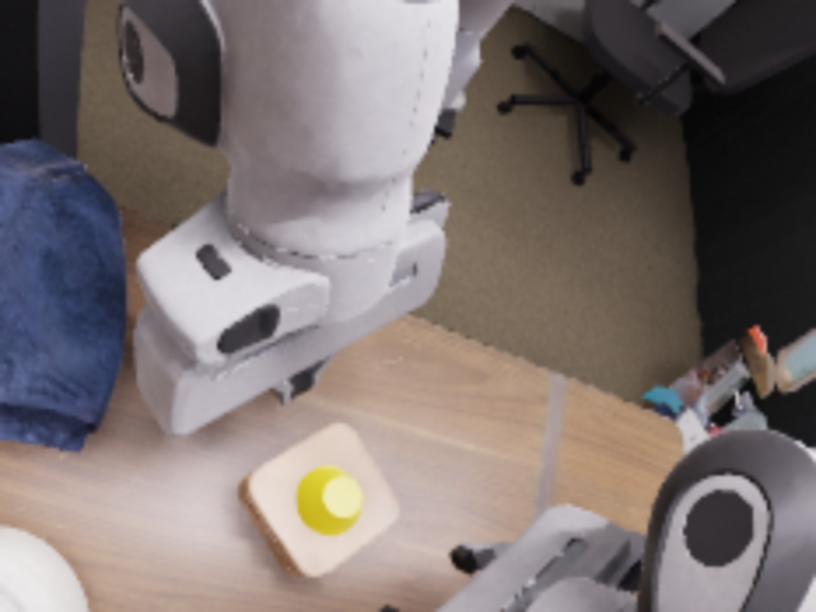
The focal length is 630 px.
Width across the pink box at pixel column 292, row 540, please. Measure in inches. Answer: 4.2 inches
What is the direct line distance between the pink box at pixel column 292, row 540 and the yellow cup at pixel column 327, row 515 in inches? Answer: 1.4 inches
